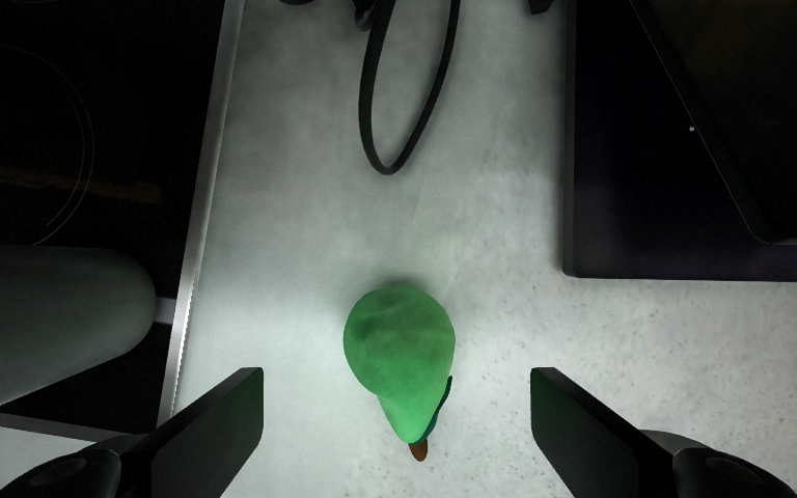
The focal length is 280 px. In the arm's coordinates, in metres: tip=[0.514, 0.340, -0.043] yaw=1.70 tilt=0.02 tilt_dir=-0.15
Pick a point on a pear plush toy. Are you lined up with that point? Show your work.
Pear plush toy: pixel (396, 337)
Spot straight below the gripper: (398, 353)
Gap right in the picture ~ -0.001 m
Gap up in the picture ~ 0.006 m
Picture right, in the arm's axes = (cos(yaw), sin(yaw)) = (cos(1.70), sin(1.70)) = (-0.129, 0.992)
Picture up, in the arm's axes = (-sin(yaw), cos(yaw)) = (-0.992, -0.129)
Move = gap right * picture right + gap up * picture up = -0.001 * (-0.129, 0.992) + 0.006 * (-0.992, -0.129) = (-0.006, -0.002) m
New position = tip + move = (0.514, 0.340) + (-0.006, -0.002) = (0.508, 0.338) m
Length of the move = sqrt((-0.006)**2 + (-0.002)**2) = 0.006 m
Lined up (within 0.02 m)? 0.006 < 0.02, so yes
